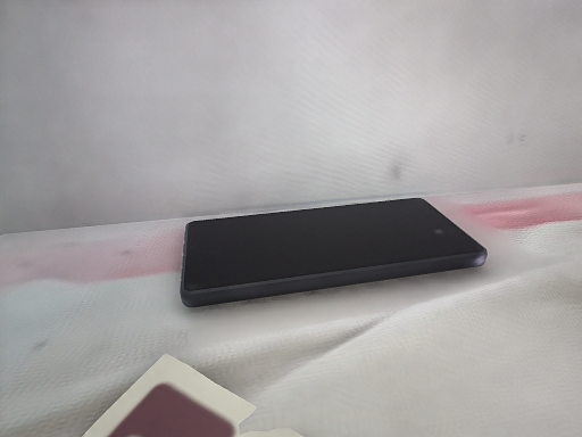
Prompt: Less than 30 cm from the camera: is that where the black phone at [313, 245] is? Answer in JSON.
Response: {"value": true}

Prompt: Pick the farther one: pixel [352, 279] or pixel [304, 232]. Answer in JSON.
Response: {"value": "pixel [304, 232]"}

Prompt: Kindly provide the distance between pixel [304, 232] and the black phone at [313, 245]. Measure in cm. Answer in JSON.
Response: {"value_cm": 1.4}

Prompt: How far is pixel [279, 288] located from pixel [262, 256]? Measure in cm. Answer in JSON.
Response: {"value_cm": 2.4}

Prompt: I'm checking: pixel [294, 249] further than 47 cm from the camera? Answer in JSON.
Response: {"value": false}

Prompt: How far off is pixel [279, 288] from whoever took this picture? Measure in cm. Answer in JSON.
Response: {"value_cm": 17.5}

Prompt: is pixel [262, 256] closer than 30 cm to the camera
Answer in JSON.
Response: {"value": true}

